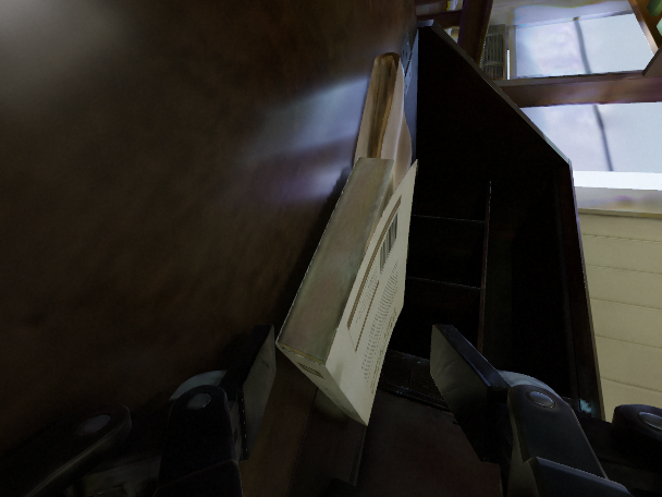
Prompt: Which of the surface at x=321, y=326 or the surface at x=499, y=339 is the shorter distance from the camera?
Response: The surface at x=321, y=326 is nearer the lens.

Prompt: Say the depth of the surface at x=49, y=100.
Response: Approximately 0.053 meters.

Prompt: Tell me how far it is between the surface at x=321, y=326 and the surface at x=160, y=270.
Response: Just about 0.060 meters.

Prompt: How much is the distance from the surface at x=184, y=108 to the surface at x=49, y=100?
Response: The distance is about 0.030 meters.

Prompt: Say the depth of the surface at x=184, y=108.
Response: 0.078 meters from the camera.

